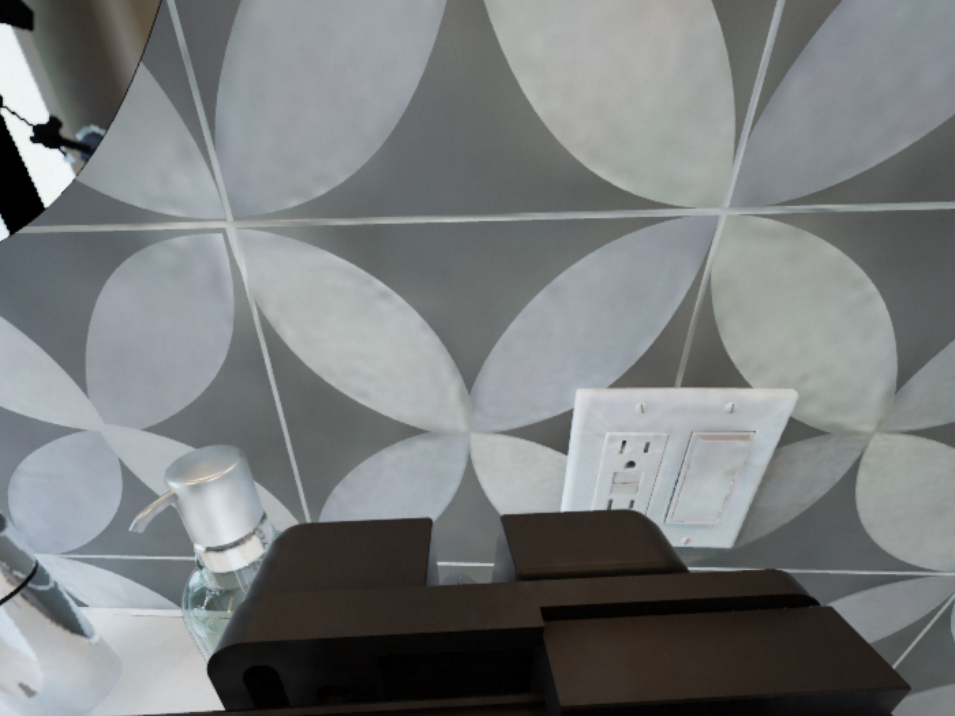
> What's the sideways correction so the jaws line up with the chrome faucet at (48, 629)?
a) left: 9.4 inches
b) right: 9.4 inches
a
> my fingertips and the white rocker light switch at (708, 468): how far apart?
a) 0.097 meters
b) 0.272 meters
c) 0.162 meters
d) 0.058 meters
c
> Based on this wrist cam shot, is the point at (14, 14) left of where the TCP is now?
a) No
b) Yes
b
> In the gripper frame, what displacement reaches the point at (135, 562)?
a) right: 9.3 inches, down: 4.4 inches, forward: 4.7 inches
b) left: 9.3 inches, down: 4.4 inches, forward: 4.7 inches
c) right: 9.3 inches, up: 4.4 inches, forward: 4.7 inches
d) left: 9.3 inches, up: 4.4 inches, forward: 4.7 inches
b
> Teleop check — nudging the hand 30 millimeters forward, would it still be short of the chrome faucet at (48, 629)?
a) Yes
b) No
a
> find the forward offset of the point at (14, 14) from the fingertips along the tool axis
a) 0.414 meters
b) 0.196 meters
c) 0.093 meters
c
